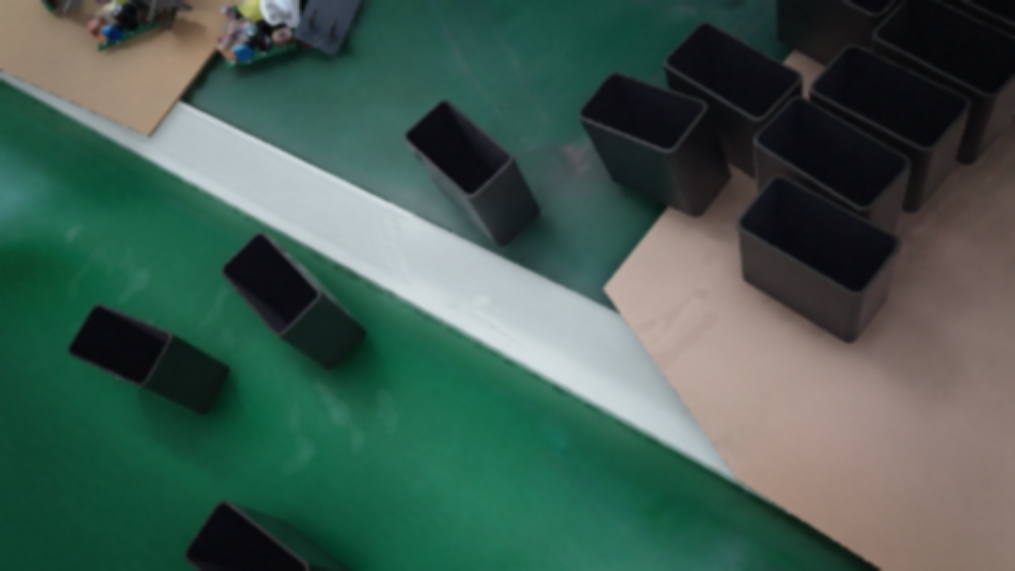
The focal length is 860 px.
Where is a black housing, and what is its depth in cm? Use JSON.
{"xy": [827, 161], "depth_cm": 37.0}
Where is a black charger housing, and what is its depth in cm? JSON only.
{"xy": [456, 171], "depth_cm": 45.0}
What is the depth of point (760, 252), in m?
0.336
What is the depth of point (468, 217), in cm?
43.1
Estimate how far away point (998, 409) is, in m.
0.326
